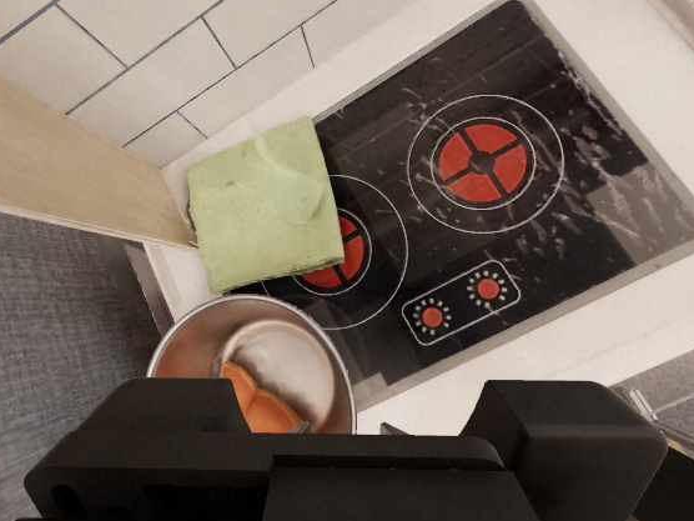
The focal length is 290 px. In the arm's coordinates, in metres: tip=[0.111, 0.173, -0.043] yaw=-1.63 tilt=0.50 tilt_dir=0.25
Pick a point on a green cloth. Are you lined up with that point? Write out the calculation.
Green cloth: at (288, 230)
Spot straight below the gripper: (349, 414)
Error right in the image ≈ -0.044 m
Error up in the image ≈ 0.112 m
Image right, in the arm's axes = (cos(yaw), sin(yaw)) = (cos(-1.63), sin(-1.63)) = (-0.059, -0.998)
Image up, in the arm's axes = (-sin(yaw), cos(yaw)) = (0.998, -0.059)
Move = error right * image right + error up * image up = -0.044 * (-0.059, -0.998) + 0.112 * (0.998, -0.059) = (0.114, 0.037) m
Goal = tip + move = (0.111, 0.173) + (0.114, 0.037) = (0.225, 0.210) m
Length of the move = sqrt(0.114^2 + 0.037^2) = 0.120 m
Lined up (within 0.02 m)? 0.120 >= 0.02, so no
